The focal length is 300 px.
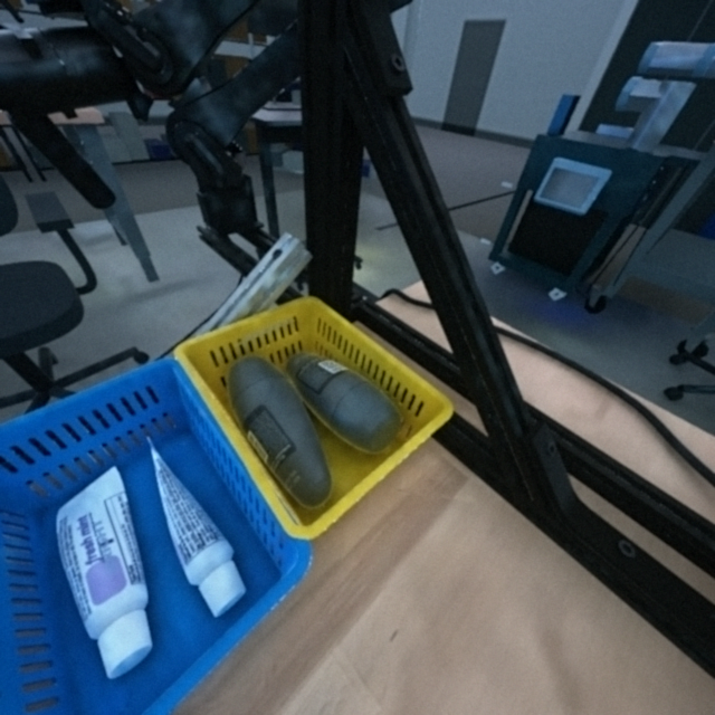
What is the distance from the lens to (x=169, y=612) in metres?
0.146

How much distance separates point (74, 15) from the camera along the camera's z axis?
28.3cm

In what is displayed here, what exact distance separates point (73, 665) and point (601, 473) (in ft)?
0.994

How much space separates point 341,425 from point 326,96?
191 millimetres

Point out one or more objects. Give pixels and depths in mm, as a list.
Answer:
- grey toiletry bottle (356,408): 188 mm
- white toothpaste tube (111,549): 151 mm

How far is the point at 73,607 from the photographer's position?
0.476ft

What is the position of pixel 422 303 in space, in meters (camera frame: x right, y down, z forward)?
(0.078, -0.065, 0.355)

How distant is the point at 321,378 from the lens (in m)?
0.214

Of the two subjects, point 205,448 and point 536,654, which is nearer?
point 536,654

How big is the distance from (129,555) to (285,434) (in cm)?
9.6

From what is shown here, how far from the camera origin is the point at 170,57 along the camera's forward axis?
286mm

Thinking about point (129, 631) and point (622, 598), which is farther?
point (622, 598)

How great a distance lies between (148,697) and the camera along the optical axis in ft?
0.415

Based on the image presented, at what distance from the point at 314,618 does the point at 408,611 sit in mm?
49

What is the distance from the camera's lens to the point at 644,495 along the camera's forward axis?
190 millimetres

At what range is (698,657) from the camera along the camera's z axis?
0.479 feet

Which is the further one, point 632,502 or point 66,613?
point 632,502

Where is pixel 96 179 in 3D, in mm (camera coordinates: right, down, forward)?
(-311, -212, 354)
